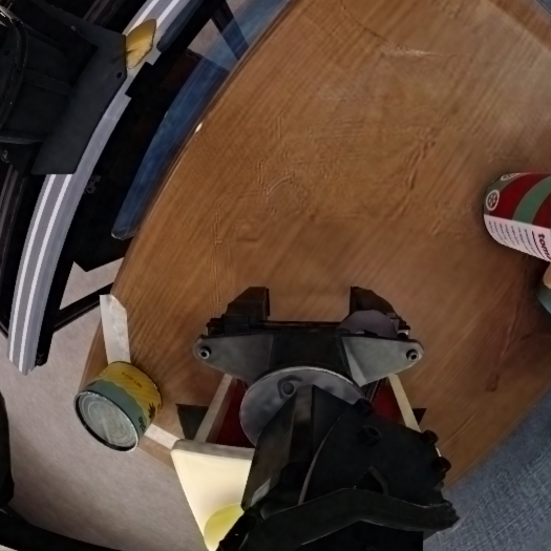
Depth comparison of the spot at [322, 112] and the metal can near [130, 411]: the farther is the metal can near [130, 411].
Along the camera's viewing axis, the spot at [26, 172] is 8.8 in out.
The spot at [427, 454] is at a depth of 2.7 in.
The spot at [527, 297] sits deeper in the scene than the spot at [339, 13], by 1.4 in.
The spot at [322, 15] is at a depth of 6.7 in.
The distance from the camera to the spot at [431, 353] is 8.9 in.
